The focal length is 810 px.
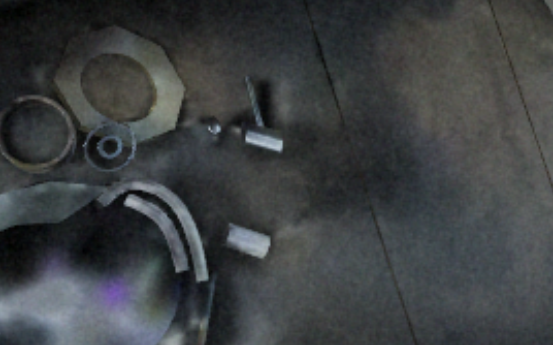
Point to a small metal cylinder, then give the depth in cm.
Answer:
(271, 141), 64.6 cm

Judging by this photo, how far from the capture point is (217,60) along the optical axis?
0.67 metres

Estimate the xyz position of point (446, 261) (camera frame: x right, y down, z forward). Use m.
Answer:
(0.148, 0.077, 0.685)

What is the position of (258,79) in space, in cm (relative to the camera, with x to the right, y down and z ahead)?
(-1.3, -7.6, 67.7)

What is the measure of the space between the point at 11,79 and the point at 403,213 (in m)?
0.33

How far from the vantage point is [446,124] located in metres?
0.72

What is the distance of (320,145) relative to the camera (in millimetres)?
678

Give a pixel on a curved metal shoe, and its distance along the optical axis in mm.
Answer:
[182, 242], 625 mm

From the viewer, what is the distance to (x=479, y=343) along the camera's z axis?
67.5 cm

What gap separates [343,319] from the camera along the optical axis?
2.123 ft

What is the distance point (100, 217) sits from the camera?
0.61 metres

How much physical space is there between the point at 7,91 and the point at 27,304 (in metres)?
0.16

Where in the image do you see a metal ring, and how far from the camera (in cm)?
(13, 108), 60.9 cm

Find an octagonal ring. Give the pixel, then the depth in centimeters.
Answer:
[75, 98], 61.9 centimeters

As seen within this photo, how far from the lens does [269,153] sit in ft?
2.14

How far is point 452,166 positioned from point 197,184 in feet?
0.75

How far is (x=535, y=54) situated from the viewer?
76.1 cm
